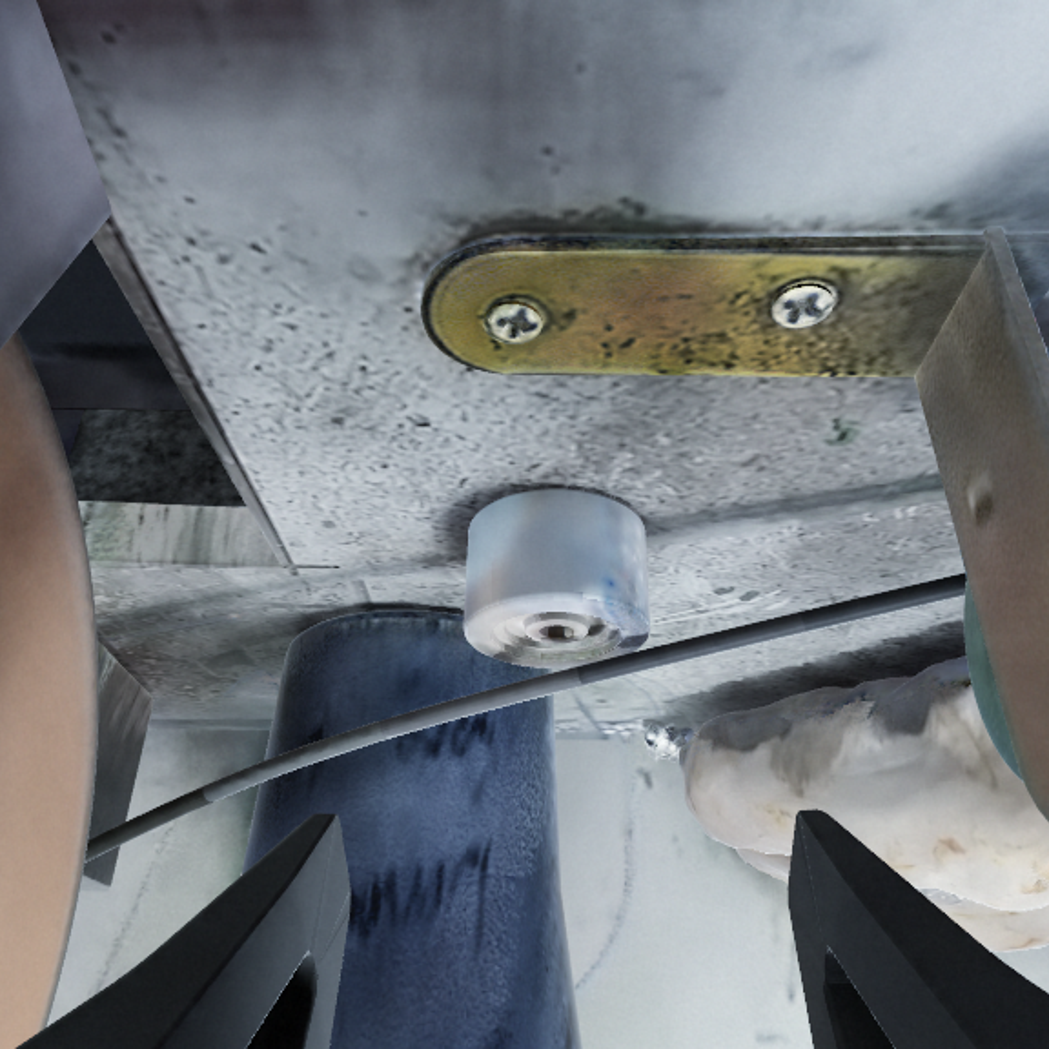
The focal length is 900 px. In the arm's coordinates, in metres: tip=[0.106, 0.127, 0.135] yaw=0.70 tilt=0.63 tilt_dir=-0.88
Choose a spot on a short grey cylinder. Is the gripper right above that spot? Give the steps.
Short grey cylinder: pixel (558, 560)
Spot straight below the gripper: (565, 443)
Error right in the image ≈ -0.002 m
Error up in the image ≈ -0.012 m
Image right, in the arm's axes = (cos(yaw), sin(yaw)) = (cos(0.70), sin(0.70)) = (0.765, 0.644)
Image up, in the arm's axes = (-sin(yaw), cos(yaw)) = (-0.644, 0.765)
Move = error right × image right + error up × image up = -0.002 × (0.765, 0.644) + (-0.012) × (-0.644, 0.765) = (0.006, -0.010) m
Goal = tip + move = (0.106, 0.127) + (0.006, -0.010) = (0.112, 0.117) m
Distance to move = √(0.006² + (-0.010)²) = 0.012 m
Lined up (within 0.02 m)? 0.012 < 0.02, so yes
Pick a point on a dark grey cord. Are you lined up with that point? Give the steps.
Dark grey cord: pixel (212, 789)
Spot straight below the gripper: (565, 443)
Error right in the image ≈ -0.064 m
Error up in the image ≈ -0.051 m
Image right, in the arm's axes = (cos(yaw), sin(yaw)) = (cos(0.70), sin(0.70)) = (0.765, 0.644)
Image up, in the arm's axes = (-sin(yaw), cos(yaw)) = (-0.644, 0.765)
Move = error right × image right + error up × image up = -0.064 × (0.765, 0.644) + (-0.051) × (-0.644, 0.765) = (-0.016, -0.080) m
Goal = tip + move = (0.106, 0.127) + (-0.016, -0.080) = (0.090, 0.047) m
Distance to move = √((-0.016)² + (-0.080)²) = 0.082 m
Lined up (within 0.02 m)? 0.082 ≥ 0.02, so no
